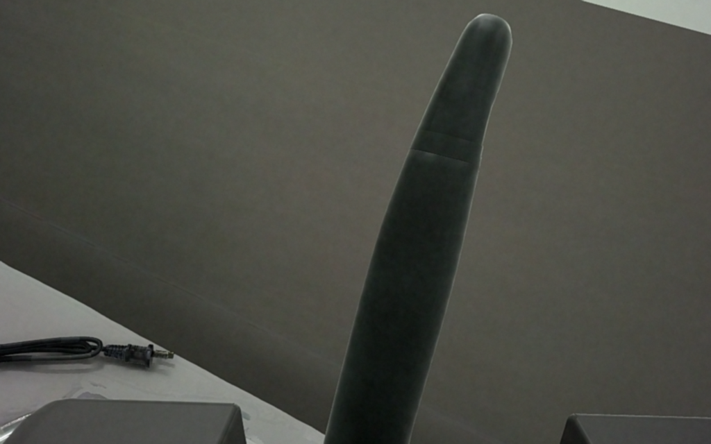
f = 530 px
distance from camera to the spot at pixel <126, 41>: 853 millimeters.
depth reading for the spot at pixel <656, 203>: 644 millimeters.
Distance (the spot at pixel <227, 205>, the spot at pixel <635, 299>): 625 millimeters.
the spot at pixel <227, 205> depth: 891 millimeters.
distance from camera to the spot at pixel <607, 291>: 703 millimeters.
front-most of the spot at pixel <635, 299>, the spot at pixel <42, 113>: The spot at pixel <635, 299>.
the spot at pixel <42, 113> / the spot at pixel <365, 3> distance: 659 millimeters.
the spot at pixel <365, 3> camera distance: 690 millimeters.
